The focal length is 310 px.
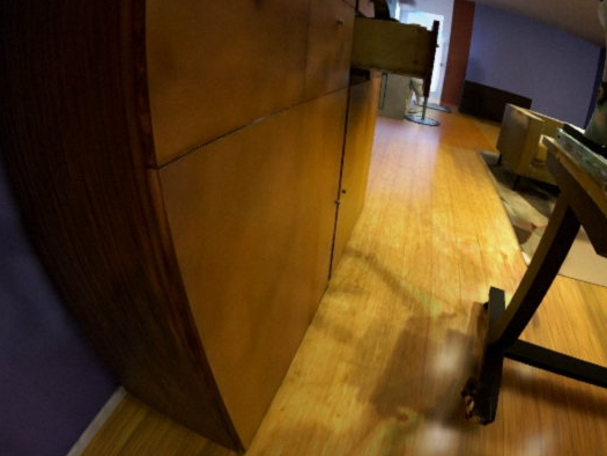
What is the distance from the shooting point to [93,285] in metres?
0.398

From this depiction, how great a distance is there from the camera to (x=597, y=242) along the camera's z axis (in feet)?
1.155

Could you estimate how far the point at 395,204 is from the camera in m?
1.788

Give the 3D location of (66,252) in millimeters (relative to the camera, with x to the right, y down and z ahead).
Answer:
(-373, 36, 388)

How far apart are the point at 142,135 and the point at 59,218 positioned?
0.244 meters

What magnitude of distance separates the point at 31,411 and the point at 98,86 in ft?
2.378

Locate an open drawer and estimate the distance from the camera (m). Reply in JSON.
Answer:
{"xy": [383, 51], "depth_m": 0.760}

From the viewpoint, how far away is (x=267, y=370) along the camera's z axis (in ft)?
2.205

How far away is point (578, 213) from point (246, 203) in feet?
2.081

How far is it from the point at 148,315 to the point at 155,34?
0.326 meters

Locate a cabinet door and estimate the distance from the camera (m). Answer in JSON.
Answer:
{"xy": [278, 197], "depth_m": 0.515}

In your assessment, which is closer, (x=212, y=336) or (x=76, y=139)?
(x=76, y=139)

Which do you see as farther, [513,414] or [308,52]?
[513,414]

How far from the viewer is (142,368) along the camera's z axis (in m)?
0.510

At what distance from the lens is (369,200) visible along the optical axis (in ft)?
5.928

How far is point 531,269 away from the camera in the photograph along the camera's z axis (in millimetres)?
681

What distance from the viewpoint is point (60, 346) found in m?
0.524

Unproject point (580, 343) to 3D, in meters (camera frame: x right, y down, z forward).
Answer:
(1.156, 0.476, 0.862)

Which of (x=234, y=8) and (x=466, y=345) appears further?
(x=466, y=345)
